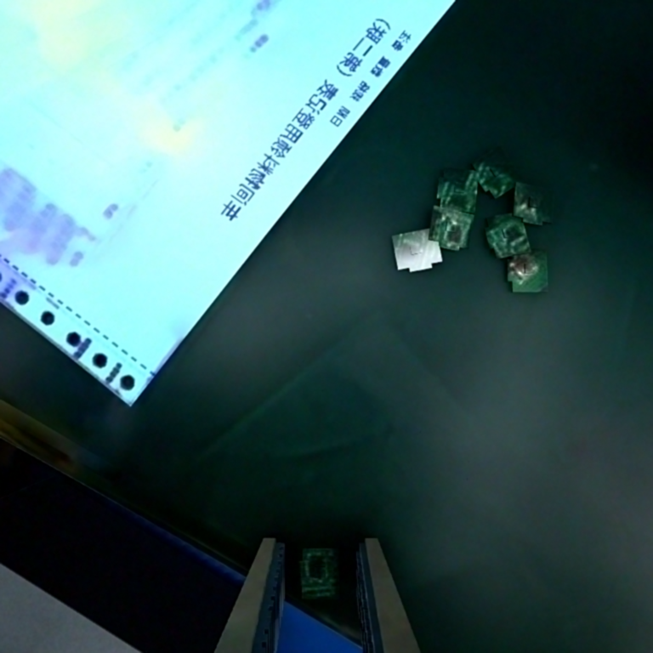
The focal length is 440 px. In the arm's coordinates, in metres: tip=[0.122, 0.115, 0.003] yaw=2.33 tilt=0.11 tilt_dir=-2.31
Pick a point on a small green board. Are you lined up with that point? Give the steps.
Small green board: at (314, 578)
Going straight down, the gripper lands at: (320, 562)
Error right in the image ≈ -0.002 m
Error up in the image ≈ -0.005 m
Image right, in the arm's axes = (cos(yaw), sin(yaw)) = (cos(2.33), sin(2.33)) = (-0.688, 0.725)
Image up, in the arm's axes = (-sin(yaw), cos(yaw)) = (-0.725, -0.688)
Move = error right × image right + error up × image up = -0.002 × (-0.688, 0.725) + (-0.005) × (-0.725, -0.688) = (0.005, 0.002) m
New position = tip + move = (0.122, 0.115) + (0.005, 0.002) = (0.127, 0.117) m
Distance to move = √(0.005² + 0.002²) = 0.005 m
Lined up (within 0.02 m)? 0.005 < 0.02, so yes
